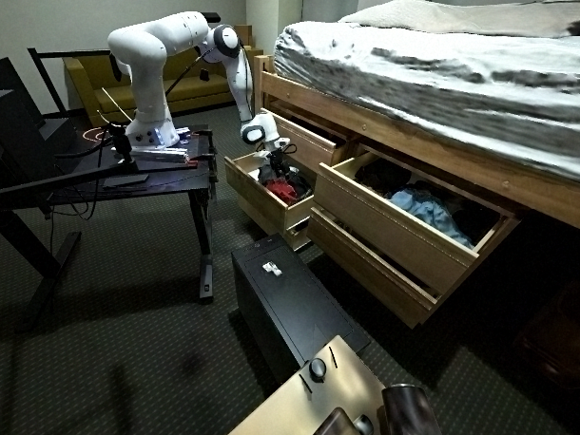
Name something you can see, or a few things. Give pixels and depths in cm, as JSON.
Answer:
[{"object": "drawer", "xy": [421, 254], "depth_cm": 86.3}]

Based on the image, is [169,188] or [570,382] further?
[570,382]

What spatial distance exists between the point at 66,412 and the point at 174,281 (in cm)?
63.7

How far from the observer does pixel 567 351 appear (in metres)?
1.12

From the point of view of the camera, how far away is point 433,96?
0.82 meters

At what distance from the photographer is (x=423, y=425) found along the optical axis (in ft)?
1.18

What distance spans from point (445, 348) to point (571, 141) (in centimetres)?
104.1

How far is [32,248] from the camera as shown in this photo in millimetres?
1138

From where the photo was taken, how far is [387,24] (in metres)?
1.14

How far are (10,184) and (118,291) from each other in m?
0.85

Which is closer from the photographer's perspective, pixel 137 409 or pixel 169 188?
pixel 169 188

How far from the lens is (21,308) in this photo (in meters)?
1.21

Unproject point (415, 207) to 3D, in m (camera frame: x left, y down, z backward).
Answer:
(-0.504, -0.047, -1.044)

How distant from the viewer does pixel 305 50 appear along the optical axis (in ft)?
3.57

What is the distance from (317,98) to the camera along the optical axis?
1168 mm

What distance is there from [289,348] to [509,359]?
1.18m

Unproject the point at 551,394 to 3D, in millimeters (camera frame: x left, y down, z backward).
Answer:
(-1110, 750, -1203)

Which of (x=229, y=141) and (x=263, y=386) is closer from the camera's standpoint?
(x=263, y=386)
